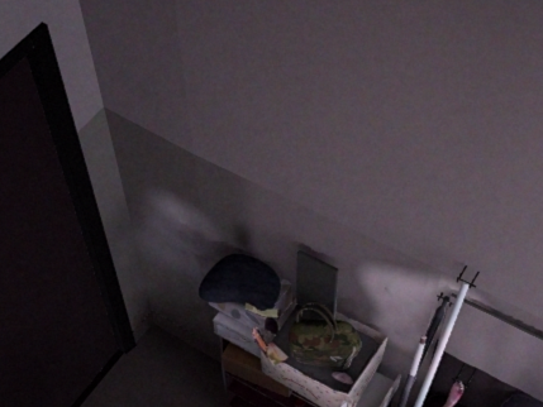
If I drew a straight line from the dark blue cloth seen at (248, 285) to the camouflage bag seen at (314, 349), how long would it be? 0.36 meters
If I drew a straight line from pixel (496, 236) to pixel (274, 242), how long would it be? 0.98 meters
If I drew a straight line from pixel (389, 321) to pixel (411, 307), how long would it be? 0.18 meters
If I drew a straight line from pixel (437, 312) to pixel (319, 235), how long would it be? 0.48 meters
